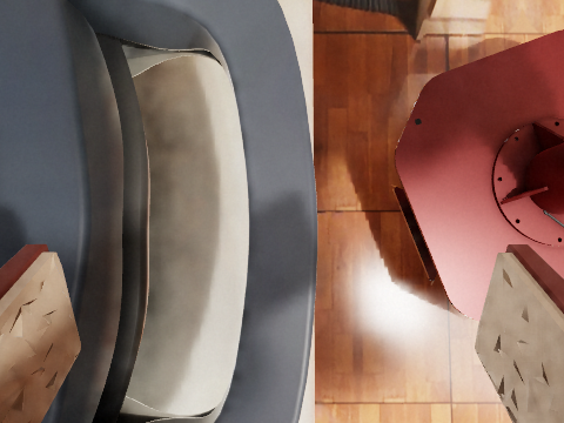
Question: quick q: pixel (427, 1) farther from cam than pixel (112, 25)? Answer yes or no.
Answer: yes

Question: From this vantage point, how far off is pixel (12, 38) (cm)? Just the number.
Answer: 11.9

Question: Guess how far pixel (561, 243) is from the lens. (in cm) Just the number.
Answer: 87.0

